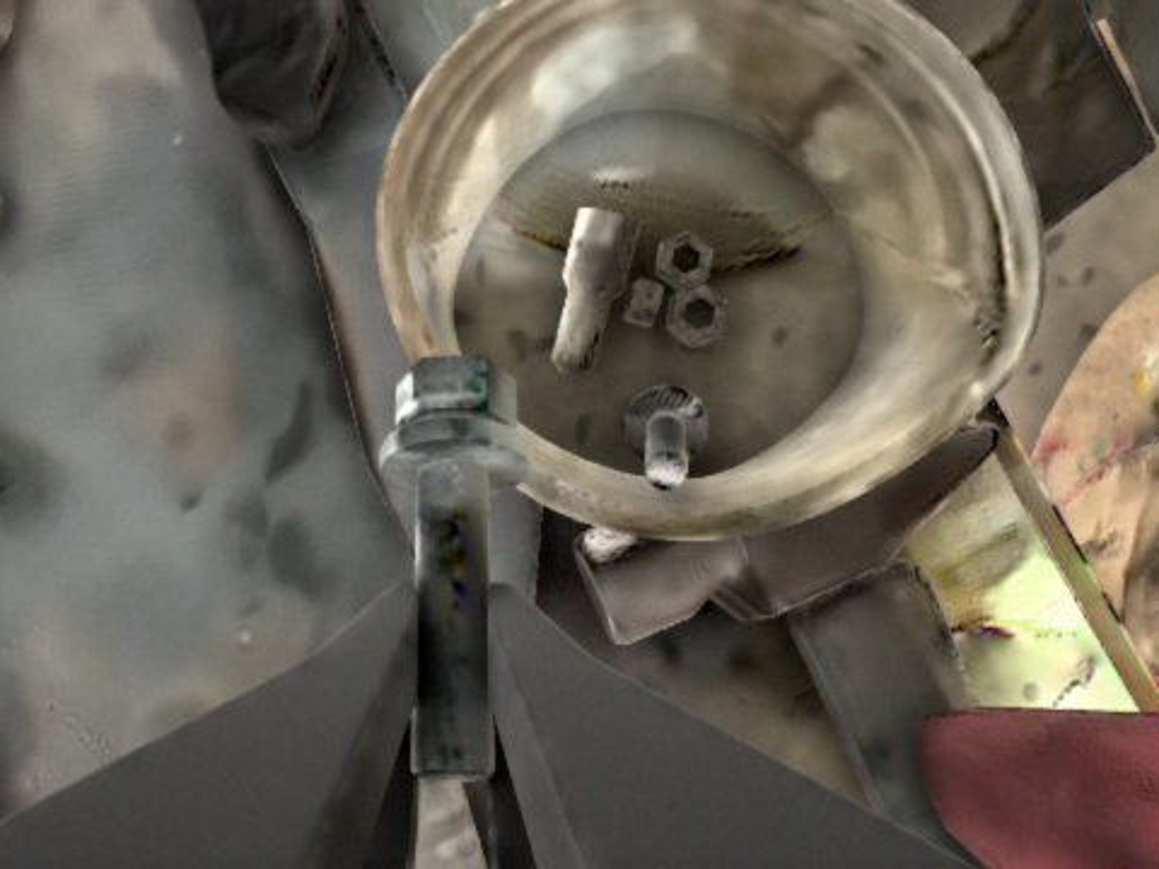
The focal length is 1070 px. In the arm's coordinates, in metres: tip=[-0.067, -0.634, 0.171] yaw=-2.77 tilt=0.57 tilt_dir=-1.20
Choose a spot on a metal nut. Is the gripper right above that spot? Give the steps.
Metal nut: pixel (672, 245)
Going straight down, the gripper lands at: (458, 608)
Error right in the picture ≈ 0.047 m
Error up in the picture ≈ 0.078 m
Picture right, in the arm's axes = (cos(yaw), sin(yaw)) = (cos(-2.77), sin(-2.77)) = (-0.932, -0.363)
Picture up, in the arm's axes = (-sin(yaw), cos(yaw)) = (0.363, -0.932)
Move = error right · picture right + error up · picture up = 0.047 · (-0.932, -0.363) + 0.078 · (0.363, -0.932) = (-0.015, -0.090) m
Target = tip + move = (-0.067, -0.634) + (-0.015, -0.090) = (-0.082, -0.724) m
Length of the move = √((-0.015)² + (-0.090)²) = 0.091 m
Lined up (within 0.02 m)? 0.091 ≥ 0.02, so no
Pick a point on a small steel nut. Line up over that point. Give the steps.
Small steel nut: pixel (679, 302)
Going straight down, the gripper lands at: (458, 608)
Error right in the picture ≈ 0.048 m
Error up in the picture ≈ 0.066 m
Picture right, in the arm's axes = (cos(yaw), sin(yaw)) = (cos(-2.77), sin(-2.77)) = (-0.932, -0.363)
Picture up, in the arm's axes = (-sin(yaw), cos(yaw)) = (0.363, -0.932)
Move = error right · picture right + error up · picture up = 0.048 · (-0.932, -0.363) + 0.066 · (0.363, -0.932) = (-0.021, -0.079) m
Target = tip + move = (-0.067, -0.634) + (-0.021, -0.079) = (-0.088, -0.713) m
Length of the move = √((-0.021)² + (-0.079)²) = 0.082 m
Lined up already (within 0.02 m)? 0.082 ≥ 0.02, so no
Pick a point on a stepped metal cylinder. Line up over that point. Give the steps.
Stepped metal cylinder: pixel (604, 240)
Going straight down, the gripper lands at: (458, 608)
Error right in the picture ≈ 0.031 m
Error up in the picture ≈ 0.077 m
Picture right, in the arm's axes = (cos(yaw), sin(yaw)) = (cos(-2.77), sin(-2.77)) = (-0.932, -0.363)
Picture up, in the arm's axes = (-sin(yaw), cos(yaw)) = (0.363, -0.932)
Move = error right · picture right + error up · picture up = 0.031 · (-0.932, -0.363) + 0.077 · (0.363, -0.932) = (-0.001, -0.083) m
Target = tip + move = (-0.067, -0.634) + (-0.001, -0.083) = (-0.068, -0.717) m
Length of the move = √((-0.001)² + (-0.083)²) = 0.083 m
Lined up already (within 0.02 m)? 0.083 ≥ 0.02, so no
